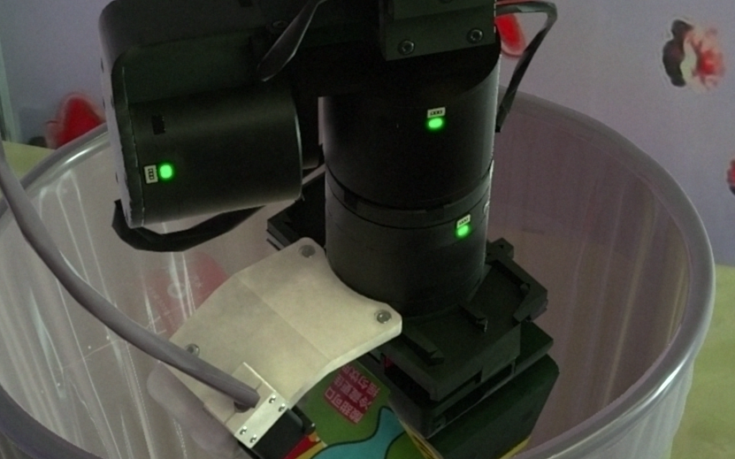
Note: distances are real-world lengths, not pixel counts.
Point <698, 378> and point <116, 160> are 514 mm apart.
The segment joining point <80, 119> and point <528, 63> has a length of 722 mm.
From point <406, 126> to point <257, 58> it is 53 mm.
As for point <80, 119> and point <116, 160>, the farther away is point <80, 119>.
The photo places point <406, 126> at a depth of 612 mm.
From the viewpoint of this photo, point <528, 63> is 686 mm away.
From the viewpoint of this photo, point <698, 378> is 1060 mm away.
